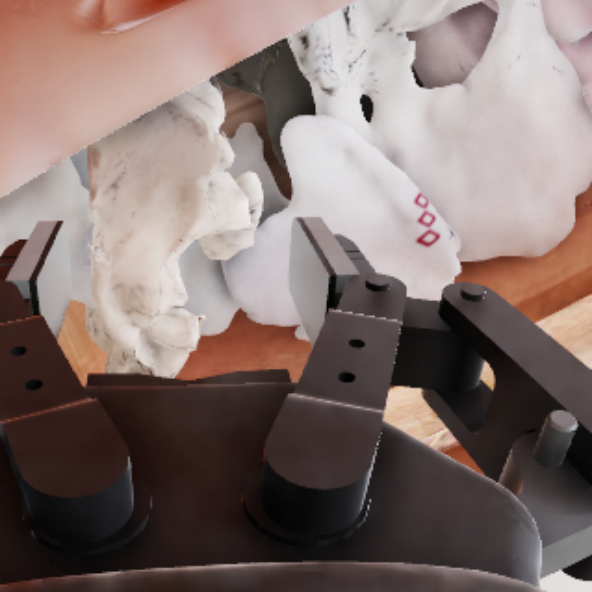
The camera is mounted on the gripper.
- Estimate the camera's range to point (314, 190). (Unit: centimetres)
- 24.8 cm, roughly.
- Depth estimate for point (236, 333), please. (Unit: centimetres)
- It's about 30.8 cm away.
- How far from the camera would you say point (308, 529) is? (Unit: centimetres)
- Close to 6.3 cm.
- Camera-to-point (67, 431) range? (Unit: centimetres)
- Around 6.3 cm.
